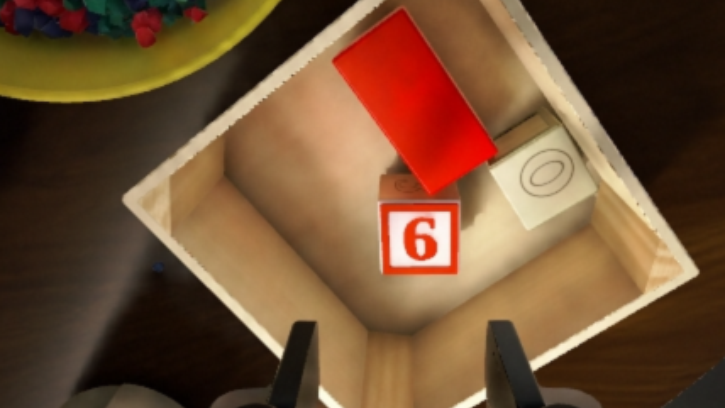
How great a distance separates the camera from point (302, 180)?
0.24 metres

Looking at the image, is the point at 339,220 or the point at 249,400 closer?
the point at 249,400

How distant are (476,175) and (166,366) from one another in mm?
176

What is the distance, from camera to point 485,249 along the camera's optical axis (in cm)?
24.5

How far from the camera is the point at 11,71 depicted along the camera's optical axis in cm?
17.3

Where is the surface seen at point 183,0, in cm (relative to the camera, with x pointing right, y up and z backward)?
(-5.4, 6.2, -17.7)

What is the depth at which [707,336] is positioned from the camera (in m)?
0.26

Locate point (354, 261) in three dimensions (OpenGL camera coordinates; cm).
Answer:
(-0.3, -2.5, -25.2)

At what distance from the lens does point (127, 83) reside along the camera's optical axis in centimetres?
16.6

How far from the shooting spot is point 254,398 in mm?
125

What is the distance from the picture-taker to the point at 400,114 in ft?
0.65

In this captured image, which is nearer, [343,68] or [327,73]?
[343,68]

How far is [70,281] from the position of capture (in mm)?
271

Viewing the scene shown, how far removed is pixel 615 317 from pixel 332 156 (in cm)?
12.1

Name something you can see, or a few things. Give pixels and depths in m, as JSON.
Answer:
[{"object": "number block", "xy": [402, 207], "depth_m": 0.208}, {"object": "wooden block", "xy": [520, 163], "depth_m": 0.200}]

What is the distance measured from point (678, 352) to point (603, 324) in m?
0.10

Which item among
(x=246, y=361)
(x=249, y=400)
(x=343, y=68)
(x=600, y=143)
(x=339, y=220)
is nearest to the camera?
(x=249, y=400)

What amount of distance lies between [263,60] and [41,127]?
0.10 metres
